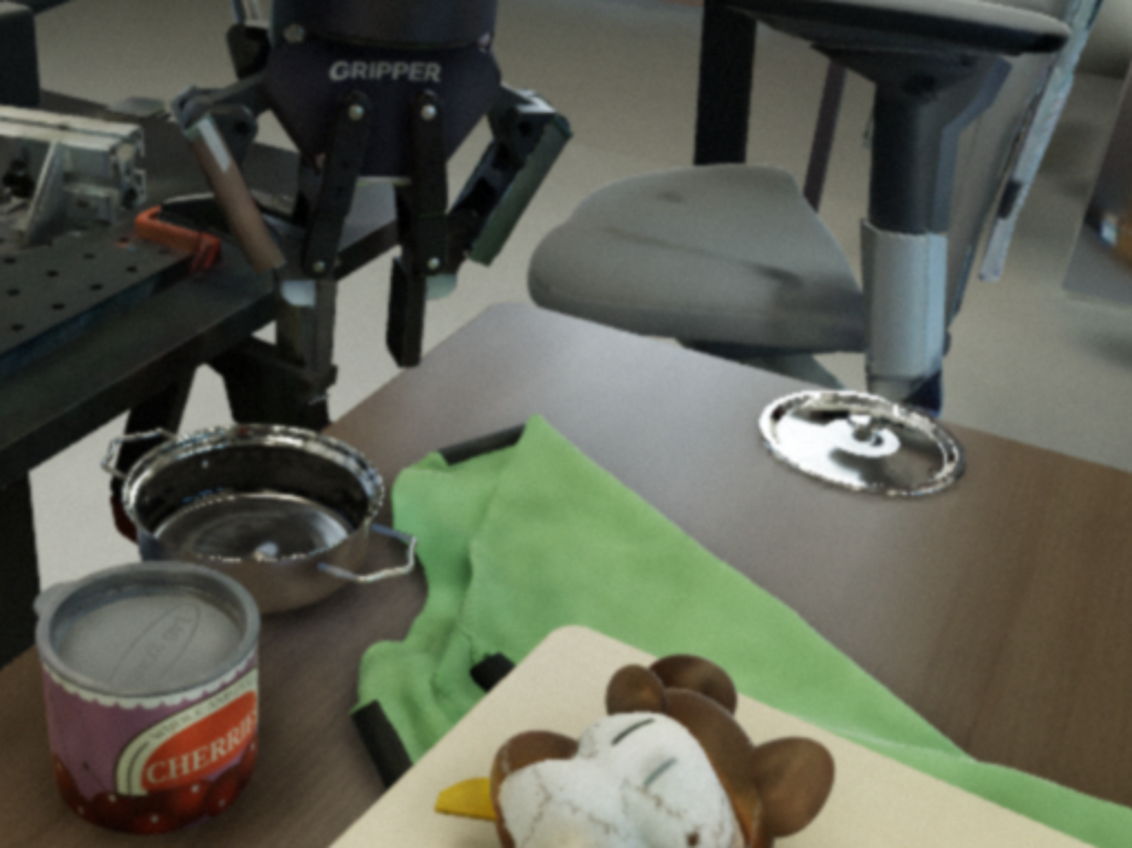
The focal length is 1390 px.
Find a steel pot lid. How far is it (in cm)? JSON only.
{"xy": [910, 442], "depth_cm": 67.1}
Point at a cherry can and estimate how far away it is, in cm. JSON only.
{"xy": [95, 736], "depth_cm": 40.3}
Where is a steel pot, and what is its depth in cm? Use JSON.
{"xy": [294, 522], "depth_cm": 57.3}
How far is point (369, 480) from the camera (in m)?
0.56
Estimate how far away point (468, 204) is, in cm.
51.7
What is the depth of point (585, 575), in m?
0.54
